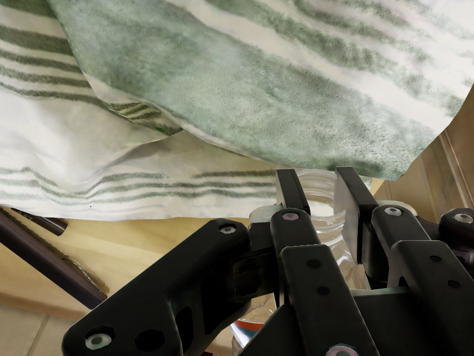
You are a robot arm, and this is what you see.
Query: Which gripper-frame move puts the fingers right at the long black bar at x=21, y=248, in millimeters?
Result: 235 left, 156 down, 200 forward
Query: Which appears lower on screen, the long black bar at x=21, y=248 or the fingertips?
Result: the long black bar at x=21, y=248
